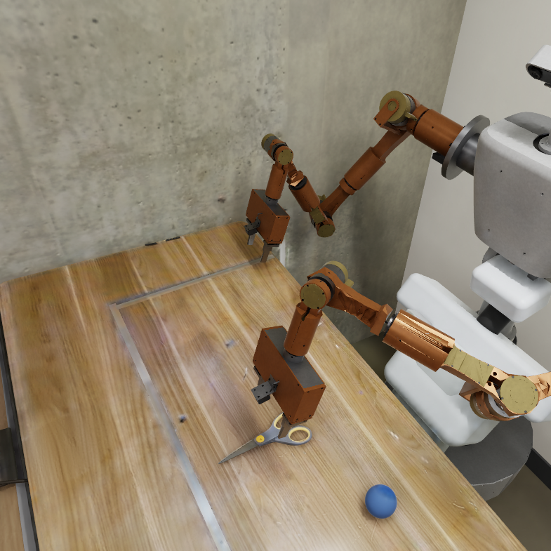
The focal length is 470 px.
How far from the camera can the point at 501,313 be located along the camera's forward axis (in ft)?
3.796

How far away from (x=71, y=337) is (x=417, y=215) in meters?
1.447

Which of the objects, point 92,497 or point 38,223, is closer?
point 92,497

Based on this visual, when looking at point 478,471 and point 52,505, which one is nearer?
point 52,505

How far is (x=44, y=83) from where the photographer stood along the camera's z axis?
1.132 metres

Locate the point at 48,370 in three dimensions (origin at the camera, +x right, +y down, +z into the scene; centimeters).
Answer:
(-51.3, 21.9, 108.5)

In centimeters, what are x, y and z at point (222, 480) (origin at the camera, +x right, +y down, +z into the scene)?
(-10.1, 39.3, 87.6)

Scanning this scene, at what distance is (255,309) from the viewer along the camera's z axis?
1248 millimetres

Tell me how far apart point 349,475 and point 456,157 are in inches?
30.94

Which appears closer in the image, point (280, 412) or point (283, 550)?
point (283, 550)

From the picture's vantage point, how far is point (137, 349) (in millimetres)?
1136

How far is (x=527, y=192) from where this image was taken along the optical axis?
0.952 meters

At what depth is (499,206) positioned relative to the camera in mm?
1041

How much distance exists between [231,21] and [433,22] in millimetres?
689

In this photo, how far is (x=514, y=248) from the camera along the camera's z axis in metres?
1.056

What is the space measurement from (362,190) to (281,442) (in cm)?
111.4

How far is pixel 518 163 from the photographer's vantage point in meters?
0.944
